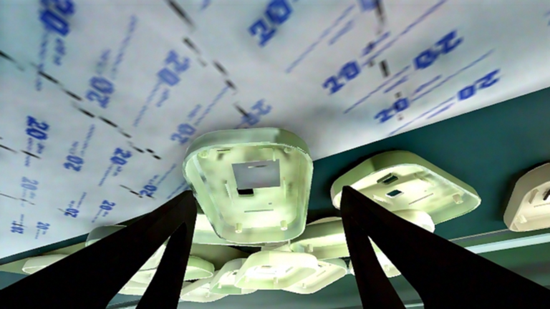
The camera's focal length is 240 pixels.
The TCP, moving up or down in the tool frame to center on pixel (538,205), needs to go 5 cm down.
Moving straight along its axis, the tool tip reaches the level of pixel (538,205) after 4 cm.
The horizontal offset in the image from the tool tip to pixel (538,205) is 20 cm right.
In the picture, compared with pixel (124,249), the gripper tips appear higher.
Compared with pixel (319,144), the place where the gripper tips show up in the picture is lower.
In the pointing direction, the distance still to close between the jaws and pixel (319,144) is 1 cm.
